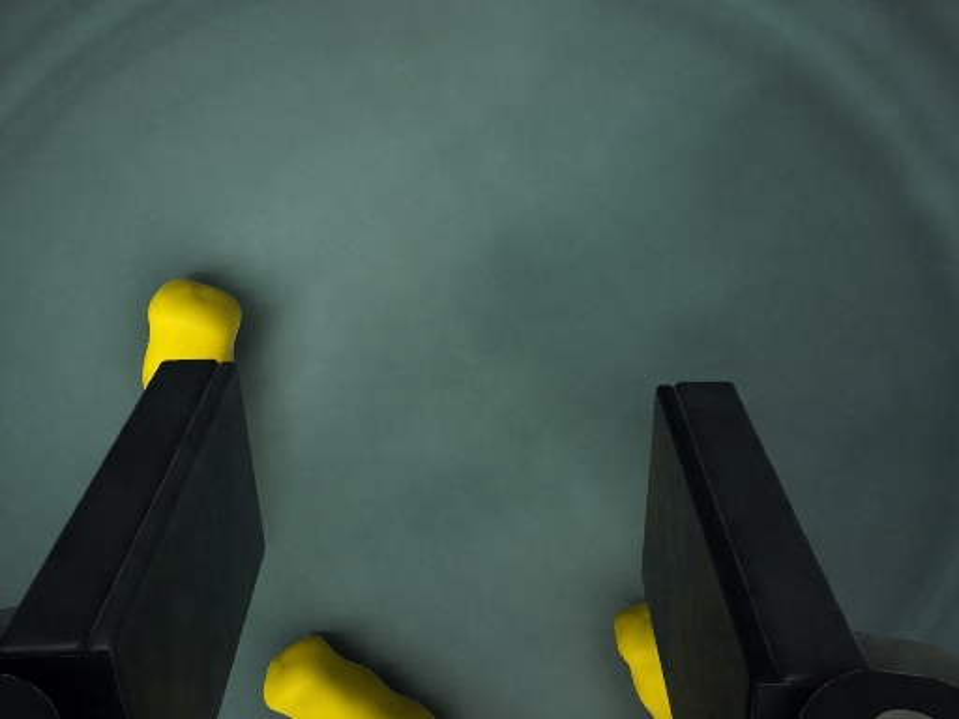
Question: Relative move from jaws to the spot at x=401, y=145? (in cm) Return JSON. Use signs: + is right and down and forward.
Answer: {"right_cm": -0.8, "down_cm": -1.6, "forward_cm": 6.2}

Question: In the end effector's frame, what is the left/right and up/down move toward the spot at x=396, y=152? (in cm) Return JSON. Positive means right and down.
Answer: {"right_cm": -0.9, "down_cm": -1.5}

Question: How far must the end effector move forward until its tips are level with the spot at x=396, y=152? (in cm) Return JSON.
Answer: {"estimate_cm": 6.2}

